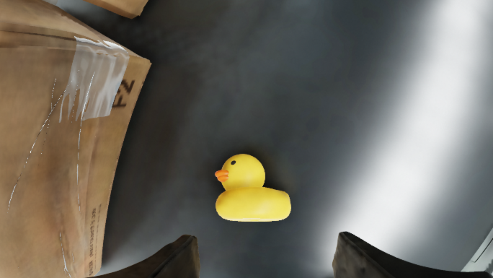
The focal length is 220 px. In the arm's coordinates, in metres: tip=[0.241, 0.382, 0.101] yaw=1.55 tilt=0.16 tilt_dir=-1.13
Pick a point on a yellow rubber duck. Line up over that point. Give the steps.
Yellow rubber duck: at (243, 172)
Where the gripper would land: (272, 218)
Gap right in the picture: about -0.019 m
Gap up in the picture: about 0.026 m
Picture right, in the arm's axes = (cos(yaw), sin(yaw)) = (cos(1.55), sin(1.55)) = (0.021, 1.000)
Picture up, in the arm's axes = (-sin(yaw), cos(yaw)) = (-1.000, 0.021)
Move = gap right * picture right + gap up * picture up = -0.019 * (0.021, 1.000) + 0.026 * (-1.000, 0.021) = (-0.026, -0.018) m
Goal = tip + move = (0.241, 0.382) + (-0.026, -0.018) = (0.215, 0.364) m
Distance to move = sqrt((-0.026)^2 + (-0.018)^2) = 0.032 m
Lined up before moving (within 0.02 m)? 0.032 >= 0.02, so no
